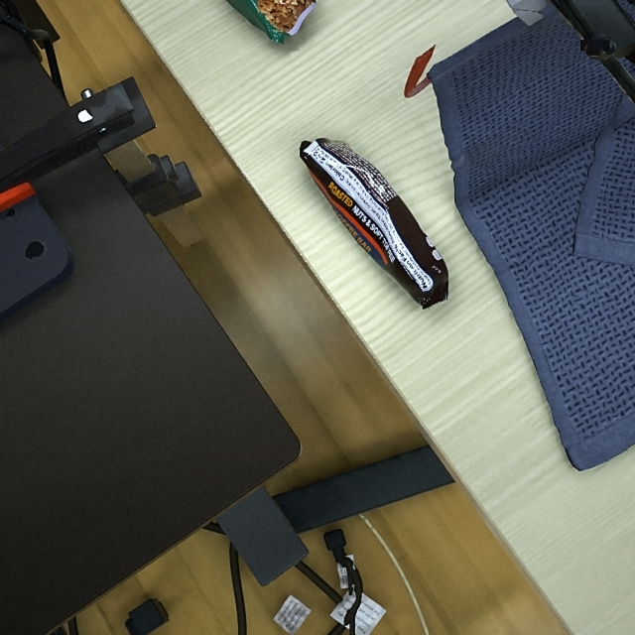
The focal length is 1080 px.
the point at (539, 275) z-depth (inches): 25.3
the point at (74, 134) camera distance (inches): 21.3
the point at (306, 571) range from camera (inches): 50.7
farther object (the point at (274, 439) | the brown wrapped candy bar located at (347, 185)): brown wrapped candy bar located at (347, 185)
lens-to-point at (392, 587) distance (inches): 50.9
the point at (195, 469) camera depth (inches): 21.4
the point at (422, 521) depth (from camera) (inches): 51.5
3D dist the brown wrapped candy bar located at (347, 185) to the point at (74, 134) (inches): 6.7
